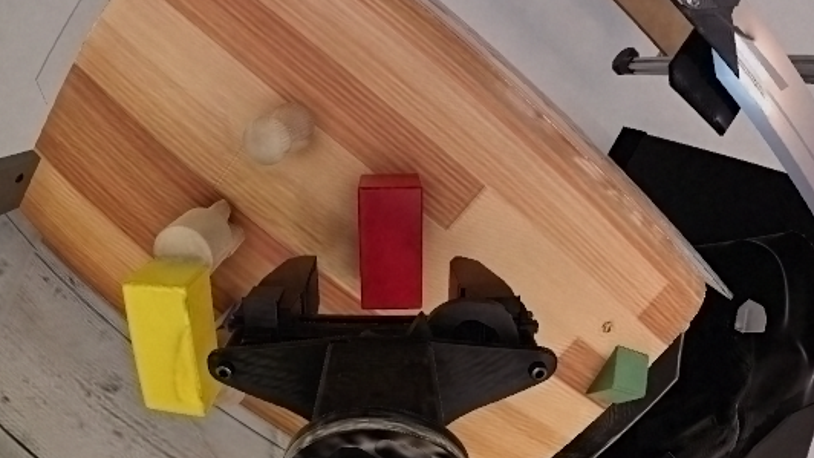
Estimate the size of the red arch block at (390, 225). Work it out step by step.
Real size ≈ 6.5 cm
Endpoints: (390, 173), (390, 309)
Size in the image = 309 - 173 = 136 px
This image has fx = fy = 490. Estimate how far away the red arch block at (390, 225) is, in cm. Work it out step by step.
Distance = focal length * real size / size in the image = 490 * 6.5 / 136 = 23.4 cm
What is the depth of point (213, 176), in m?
0.242
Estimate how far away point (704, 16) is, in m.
0.211
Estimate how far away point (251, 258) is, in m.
0.250
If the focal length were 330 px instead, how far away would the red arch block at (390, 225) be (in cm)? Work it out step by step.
Distance = focal length * real size / size in the image = 330 * 6.5 / 136 = 15.8 cm
